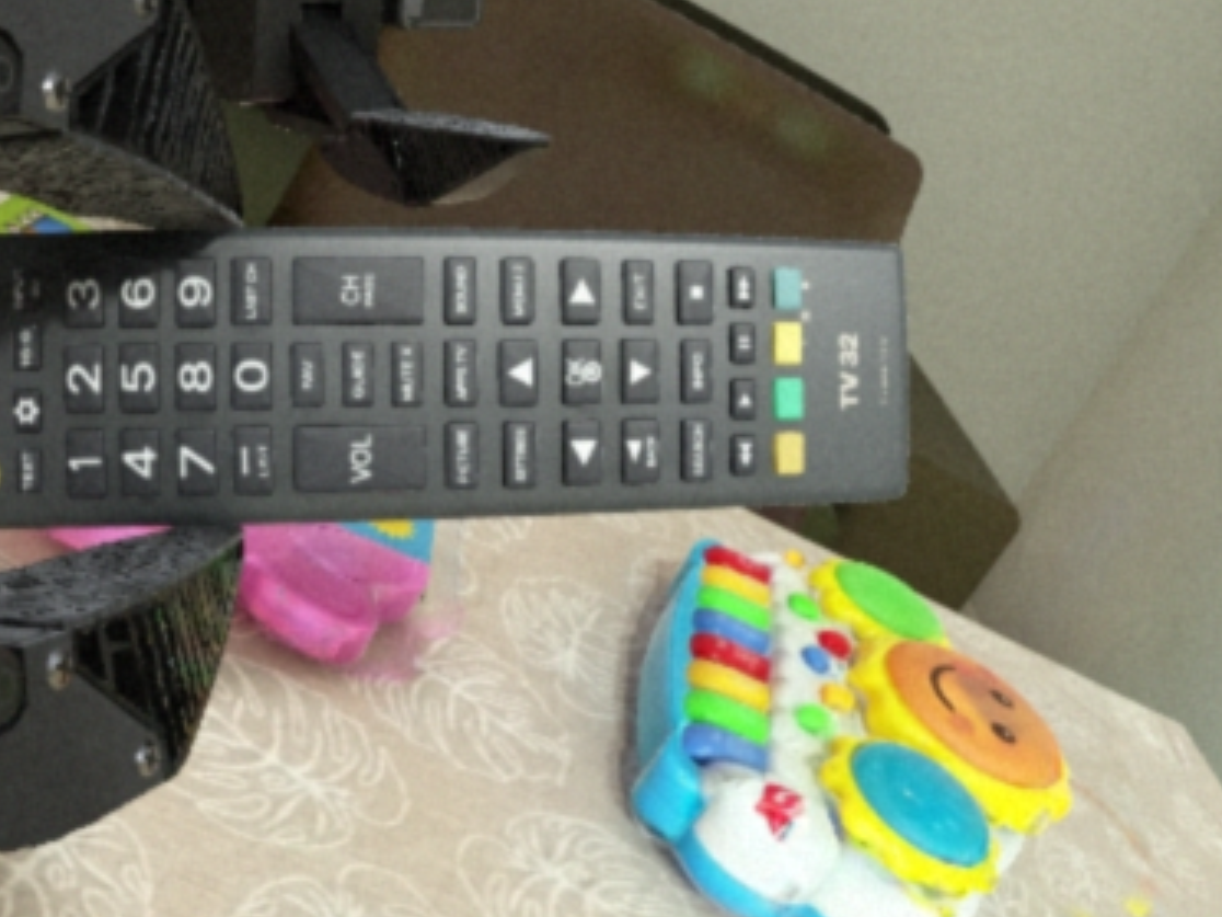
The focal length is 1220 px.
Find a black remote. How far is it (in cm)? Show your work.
Location: (100, 409)
Edges: (402, 227), (407, 519)
Size in the image = sqrt((407 - 402)^2 + (519 - 227)^2) = 292 px
Physical size: about 4.7 cm
Distance from the camera = focal length * physical size / size in the image = 1220 * 4.7 / 292 = 19.6 cm
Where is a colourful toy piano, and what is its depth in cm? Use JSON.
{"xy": [872, 728], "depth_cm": 46.3}
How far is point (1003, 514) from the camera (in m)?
1.822
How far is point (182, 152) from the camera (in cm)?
15.6
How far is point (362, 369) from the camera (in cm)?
19.0
